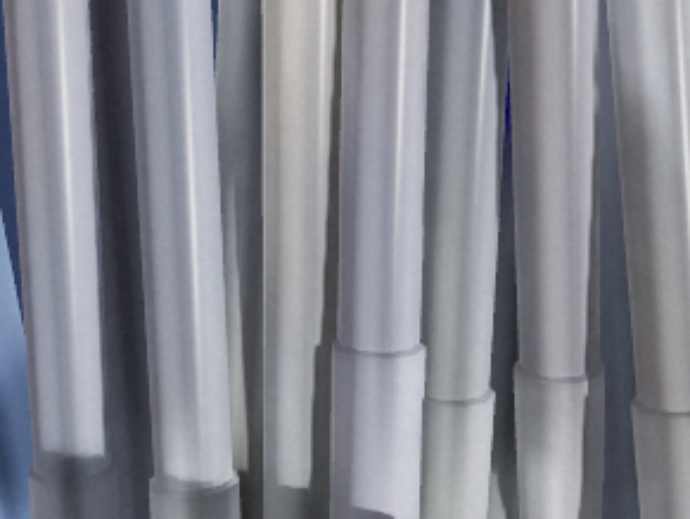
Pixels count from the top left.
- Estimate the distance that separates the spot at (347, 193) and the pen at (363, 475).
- 3.1 cm
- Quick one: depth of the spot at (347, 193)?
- 11.2 cm
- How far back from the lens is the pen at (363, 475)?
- 11.6 cm
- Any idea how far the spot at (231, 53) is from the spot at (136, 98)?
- 1.1 cm
